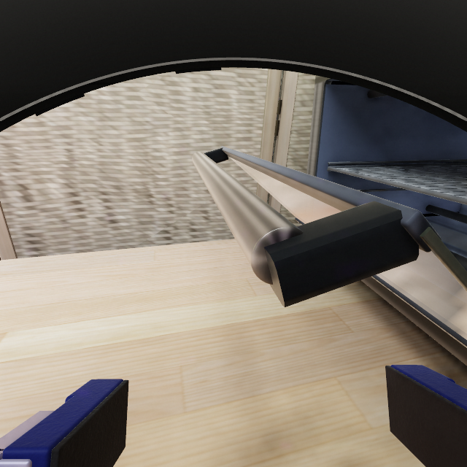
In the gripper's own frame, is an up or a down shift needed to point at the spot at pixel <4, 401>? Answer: down
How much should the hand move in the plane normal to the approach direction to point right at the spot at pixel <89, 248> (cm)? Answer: left 21.9 cm, then up 7.9 cm
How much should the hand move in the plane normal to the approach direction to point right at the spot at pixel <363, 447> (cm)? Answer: right 6.0 cm, then down 4.8 cm
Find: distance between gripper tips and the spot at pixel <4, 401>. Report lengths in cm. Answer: 17.6 cm
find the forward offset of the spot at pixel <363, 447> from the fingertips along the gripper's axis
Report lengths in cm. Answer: 6.7 cm
